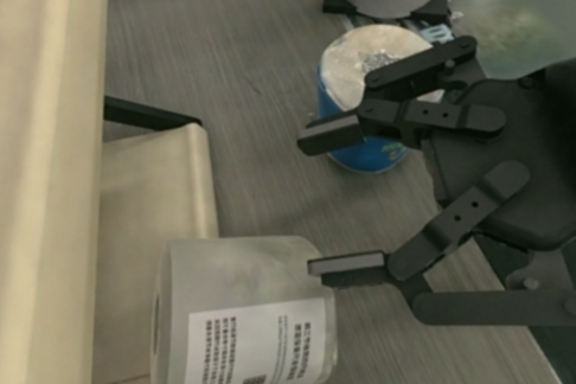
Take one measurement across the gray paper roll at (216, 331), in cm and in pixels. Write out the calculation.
Actual span ≈ 12.8 cm
Edge pixels: (151, 333), (336, 328)
Apparent span = sqrt((336 - 151)^2 + (333 - 328)^2) = 185 px
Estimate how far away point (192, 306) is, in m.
0.18
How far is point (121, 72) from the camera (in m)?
0.44
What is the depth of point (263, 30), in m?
0.46
